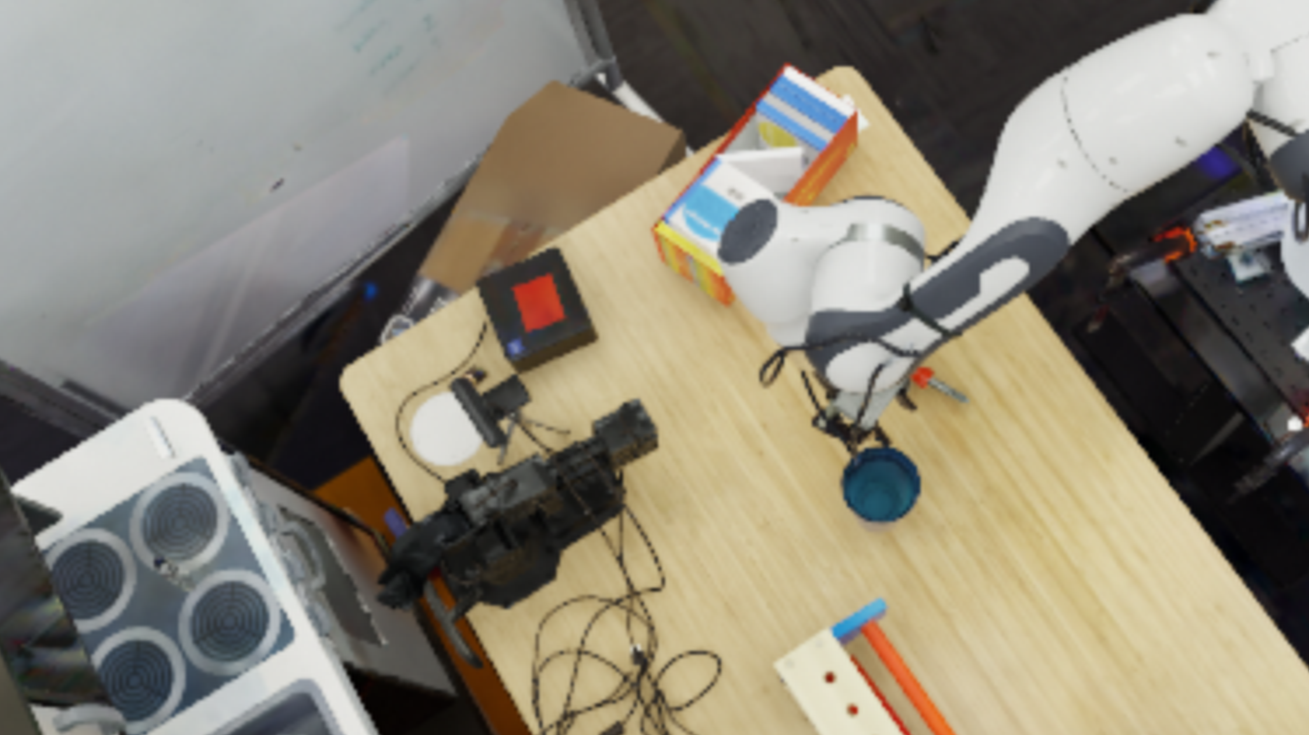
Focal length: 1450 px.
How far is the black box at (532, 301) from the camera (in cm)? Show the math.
Physical span ≈ 12.4 cm
Endpoints: (515, 262), (556, 356)
Apparent span = √((556 − 515)² + (356 − 262)²) = 103 px
Distance from the camera = focal length × physical span / apparent span = 1450 × 12.4 / 103 = 174.6 cm
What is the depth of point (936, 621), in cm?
163.3
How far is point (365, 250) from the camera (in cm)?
245.1
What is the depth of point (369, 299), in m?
2.69
